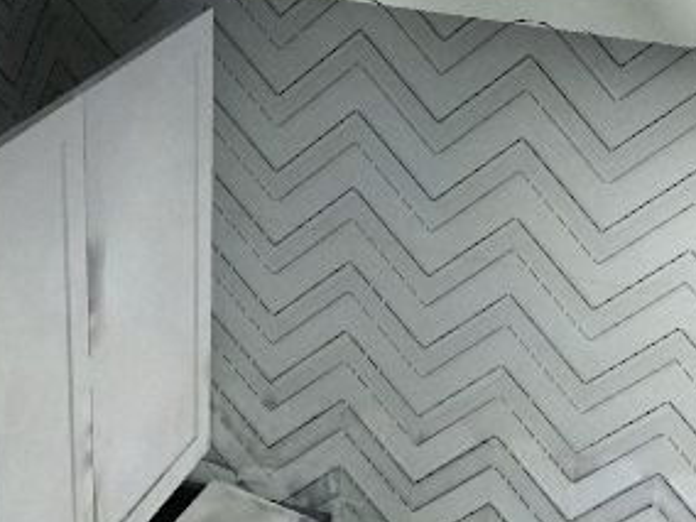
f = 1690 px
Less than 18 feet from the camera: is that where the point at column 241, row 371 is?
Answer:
yes
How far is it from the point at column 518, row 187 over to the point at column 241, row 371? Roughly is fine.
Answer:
2 feet
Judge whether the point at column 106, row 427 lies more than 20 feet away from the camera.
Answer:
no
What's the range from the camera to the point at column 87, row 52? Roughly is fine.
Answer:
10 feet
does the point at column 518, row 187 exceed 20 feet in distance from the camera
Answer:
no
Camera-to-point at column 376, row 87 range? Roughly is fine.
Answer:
10 feet
